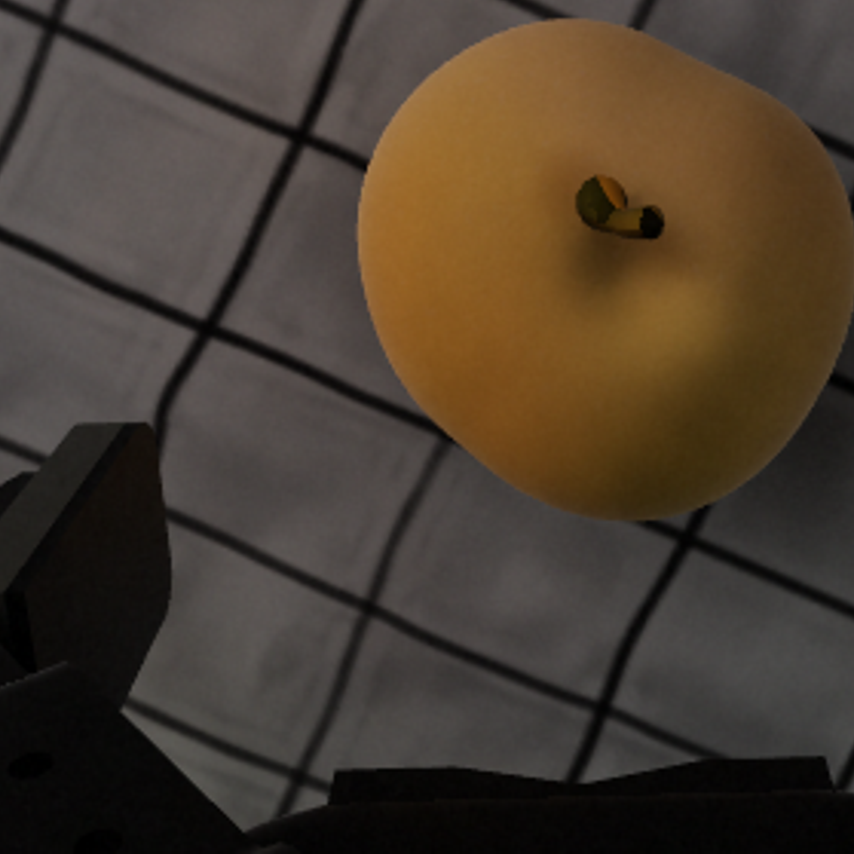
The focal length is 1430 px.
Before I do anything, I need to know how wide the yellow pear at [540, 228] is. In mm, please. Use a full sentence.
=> To fit around the yellow pear at [540, 228], the fingers should spread 73 millimetres.
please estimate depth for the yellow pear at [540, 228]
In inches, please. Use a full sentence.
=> The depth of the yellow pear at [540, 228] is 7.4 inches.
